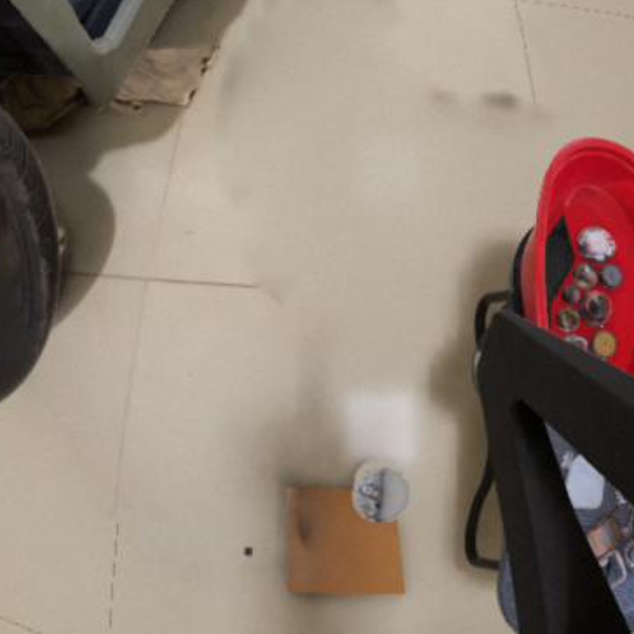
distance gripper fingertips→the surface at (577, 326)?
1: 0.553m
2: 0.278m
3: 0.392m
3: 0.392m
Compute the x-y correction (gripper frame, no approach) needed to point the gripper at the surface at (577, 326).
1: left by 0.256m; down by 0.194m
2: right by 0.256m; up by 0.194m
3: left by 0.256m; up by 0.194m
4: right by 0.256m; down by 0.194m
4: right by 0.256m; down by 0.194m
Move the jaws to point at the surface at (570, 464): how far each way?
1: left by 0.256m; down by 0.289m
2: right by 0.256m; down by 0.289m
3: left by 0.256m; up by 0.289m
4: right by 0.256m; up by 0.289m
2: right by 0.256m; down by 0.289m
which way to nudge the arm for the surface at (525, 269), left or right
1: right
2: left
1: right
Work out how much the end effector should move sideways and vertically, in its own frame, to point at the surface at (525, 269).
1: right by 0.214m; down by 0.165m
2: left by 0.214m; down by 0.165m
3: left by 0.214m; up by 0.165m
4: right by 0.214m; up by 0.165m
1: right by 0.214m; down by 0.165m
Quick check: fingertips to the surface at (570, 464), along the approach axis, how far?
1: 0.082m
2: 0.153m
2: 0.153m
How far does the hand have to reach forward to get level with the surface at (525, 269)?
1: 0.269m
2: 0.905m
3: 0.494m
1: 0.269m
